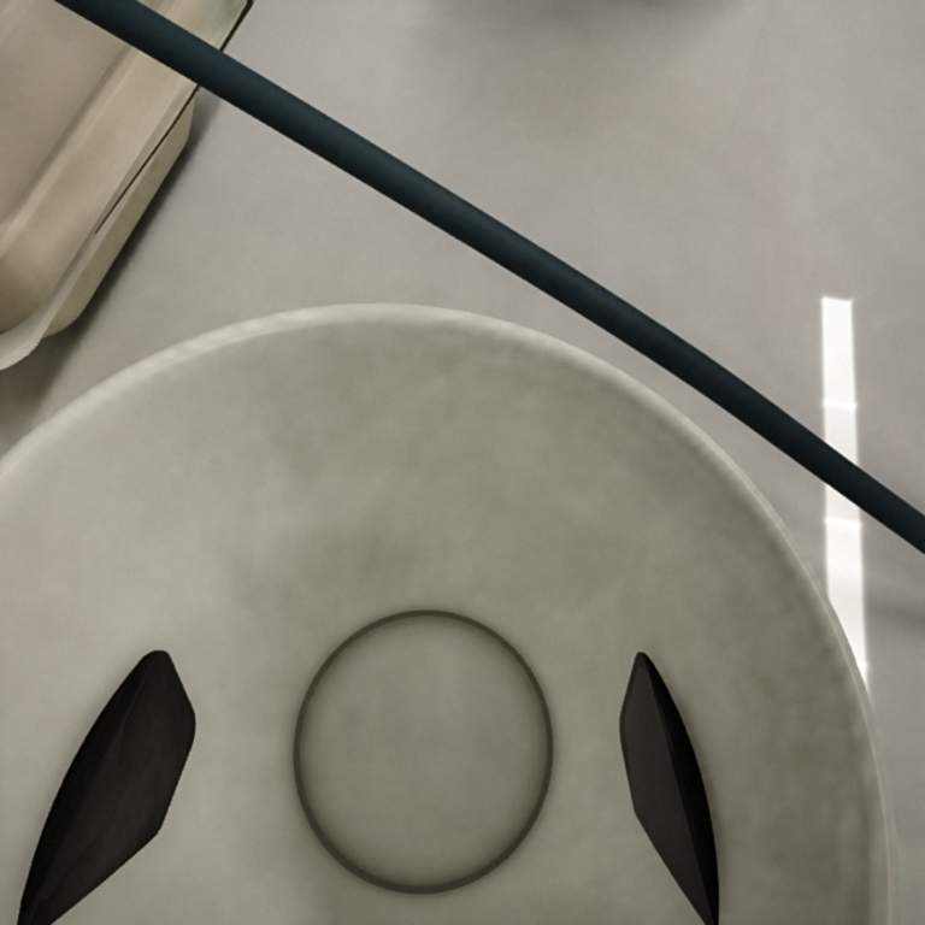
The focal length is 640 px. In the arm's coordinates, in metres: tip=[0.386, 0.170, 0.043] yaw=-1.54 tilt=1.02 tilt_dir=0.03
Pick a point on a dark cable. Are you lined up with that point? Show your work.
Dark cable: at (335, 145)
Going straight down, the gripper lands at: (422, 673)
Offset right in the picture ≈ -0.014 m
Offset up in the picture ≈ 0.088 m
Picture right, in the arm's axes = (cos(yaw), sin(yaw)) = (cos(-1.54), sin(-1.54)) = (0.031, -1.000)
Picture up, in the arm's axes = (-sin(yaw), cos(yaw)) = (1.000, 0.031)
Move = offset right · picture right + offset up · picture up = -0.014 · (0.031, -1.000) + 0.088 · (1.000, 0.031) = (0.088, 0.017) m
Target = tip + move = (0.386, 0.170) + (0.088, 0.017) = (0.474, 0.187) m
Distance to move = √(0.088² + 0.017²) = 0.090 m
Lined up (within 0.02 m)? 0.090 ≥ 0.02, so no
